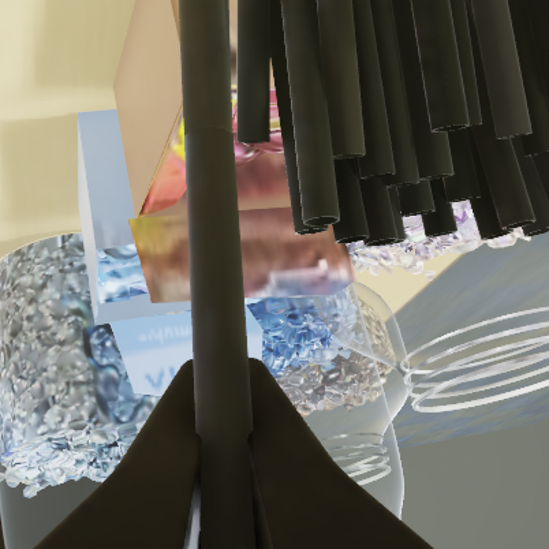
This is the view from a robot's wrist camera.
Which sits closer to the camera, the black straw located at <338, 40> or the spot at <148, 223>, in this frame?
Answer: black straw located at <338, 40>
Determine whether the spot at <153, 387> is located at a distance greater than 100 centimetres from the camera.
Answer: No
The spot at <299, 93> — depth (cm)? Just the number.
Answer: 13.8
